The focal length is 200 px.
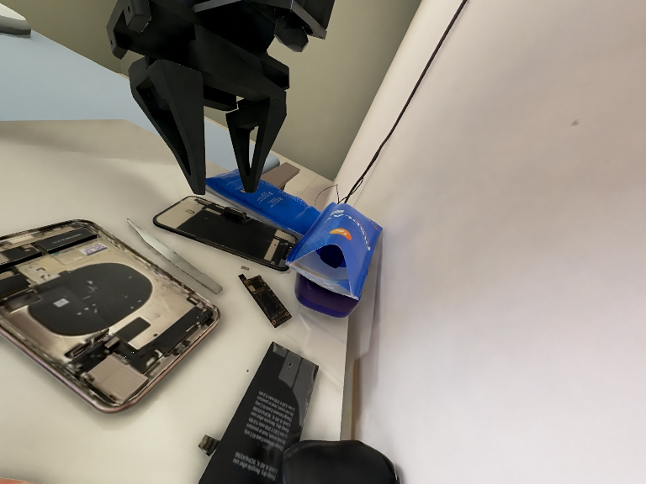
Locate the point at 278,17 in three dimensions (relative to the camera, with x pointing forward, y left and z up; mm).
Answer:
(99, 22, 110)

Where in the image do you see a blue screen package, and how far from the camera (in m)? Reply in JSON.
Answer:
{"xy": [349, 228], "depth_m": 0.191}

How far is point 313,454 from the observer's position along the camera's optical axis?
11.4 centimetres

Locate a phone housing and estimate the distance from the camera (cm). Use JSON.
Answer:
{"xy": [47, 313], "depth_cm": 12.2}

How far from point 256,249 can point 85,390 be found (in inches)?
6.05

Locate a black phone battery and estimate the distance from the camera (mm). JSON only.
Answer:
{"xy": [257, 452], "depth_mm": 113}

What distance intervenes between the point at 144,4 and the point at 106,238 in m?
0.165

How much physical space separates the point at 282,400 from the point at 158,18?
9.32 inches

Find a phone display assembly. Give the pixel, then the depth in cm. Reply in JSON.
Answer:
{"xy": [259, 249], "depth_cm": 23.5}

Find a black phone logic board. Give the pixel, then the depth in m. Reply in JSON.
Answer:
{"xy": [265, 302], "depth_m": 0.187}

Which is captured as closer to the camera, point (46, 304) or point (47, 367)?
point (47, 367)

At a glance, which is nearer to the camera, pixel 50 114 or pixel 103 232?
pixel 103 232

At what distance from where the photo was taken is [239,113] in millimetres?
183

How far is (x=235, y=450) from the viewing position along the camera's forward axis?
110mm

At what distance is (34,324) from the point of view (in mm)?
116

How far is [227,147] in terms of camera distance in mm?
1092

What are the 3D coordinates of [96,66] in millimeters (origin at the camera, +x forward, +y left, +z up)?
(1182, 1324, 1025)

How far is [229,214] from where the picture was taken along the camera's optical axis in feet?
0.836

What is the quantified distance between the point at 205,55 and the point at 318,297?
184mm

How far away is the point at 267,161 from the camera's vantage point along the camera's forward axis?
1179 millimetres

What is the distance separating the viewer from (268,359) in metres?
0.150

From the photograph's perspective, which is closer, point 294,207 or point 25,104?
point 294,207
